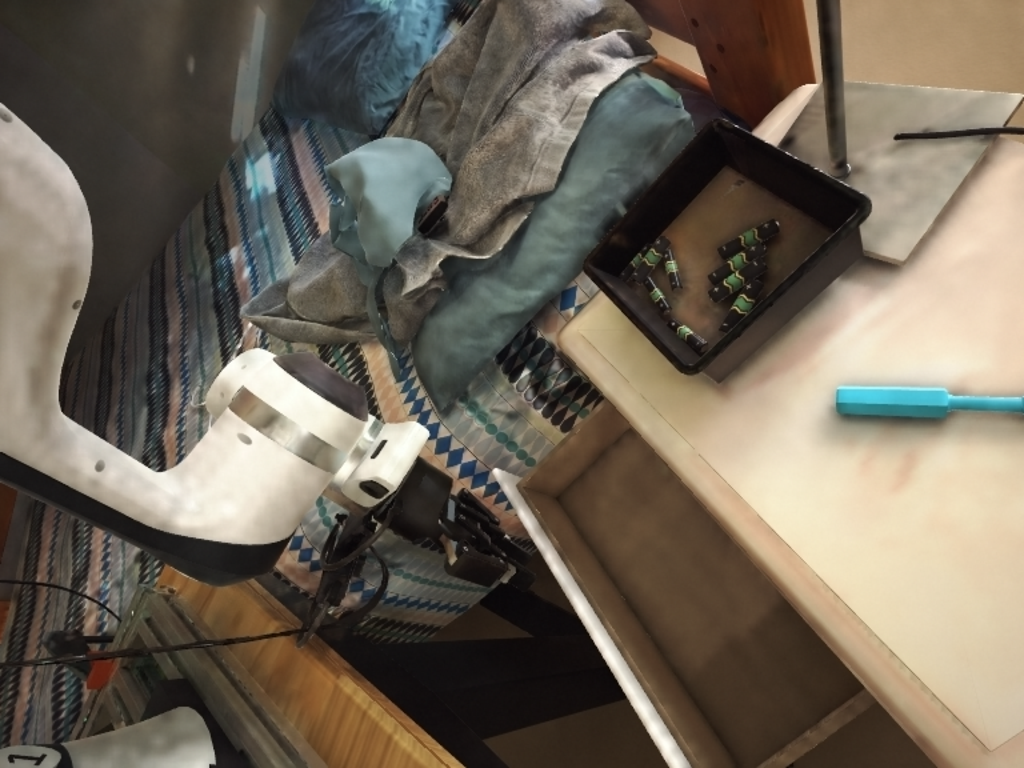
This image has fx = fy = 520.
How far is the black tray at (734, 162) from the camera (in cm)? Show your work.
True span ≈ 17.1 cm
Edge pixels: (662, 173), (799, 310)
Span in pixels = √((799 - 662)² + (310 - 173)²) = 194 px
Depth = focal length · true span / span in pixels = 520 · 17.1 / 194 = 45.8 cm
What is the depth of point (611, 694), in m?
0.872
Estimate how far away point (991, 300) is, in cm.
36.4
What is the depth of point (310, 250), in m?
1.006
